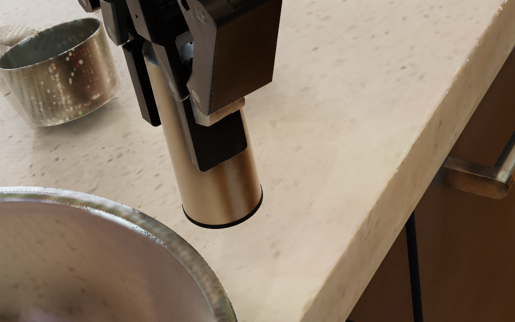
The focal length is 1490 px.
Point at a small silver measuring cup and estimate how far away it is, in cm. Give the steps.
Location: (48, 72)
Endpoints: (3, 78), (116, 66)
Size in the image = √((116 − 3)² + (78 − 66)²) = 114 px
Physical size ≈ 5.2 cm
Depth = focal length × physical size ÷ size in the image = 1490 × 5.2 ÷ 114 = 68.0 cm
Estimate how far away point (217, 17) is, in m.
0.459
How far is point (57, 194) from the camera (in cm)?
55.4
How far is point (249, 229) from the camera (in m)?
0.641
